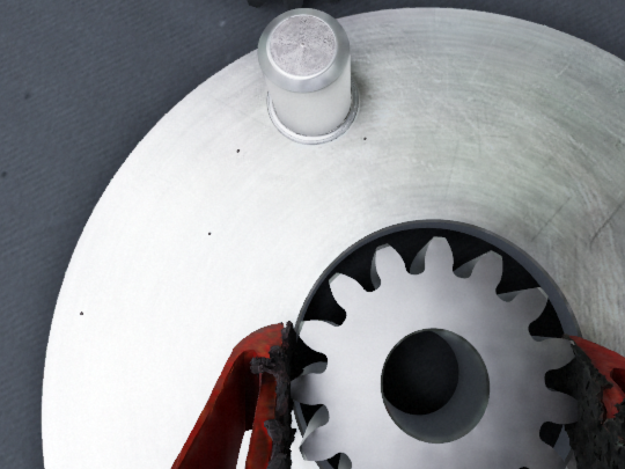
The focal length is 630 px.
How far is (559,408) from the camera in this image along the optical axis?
9.1cm

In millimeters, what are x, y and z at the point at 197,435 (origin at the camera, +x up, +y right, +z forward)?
(-22, -13, 75)

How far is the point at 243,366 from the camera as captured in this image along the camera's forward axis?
9.2cm

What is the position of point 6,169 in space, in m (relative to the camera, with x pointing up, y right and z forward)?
(0.014, -0.061, 0.129)

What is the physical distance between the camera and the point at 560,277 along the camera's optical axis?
112 mm

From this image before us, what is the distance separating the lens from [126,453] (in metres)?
0.11

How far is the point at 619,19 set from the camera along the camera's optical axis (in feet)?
0.41

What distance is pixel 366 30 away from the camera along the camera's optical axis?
0.393 ft

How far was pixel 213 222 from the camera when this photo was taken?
117 mm

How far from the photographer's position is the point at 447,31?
119 mm
